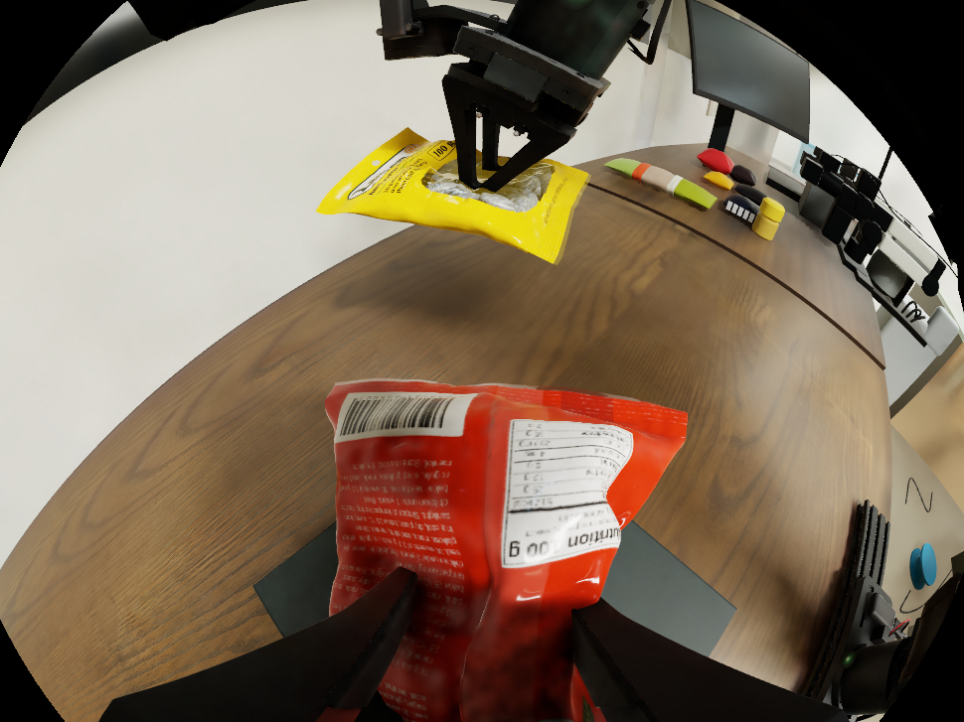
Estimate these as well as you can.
From the end effector fingertips to the yellow candy bag located at <421, 181> it is 20.6 centimeters.
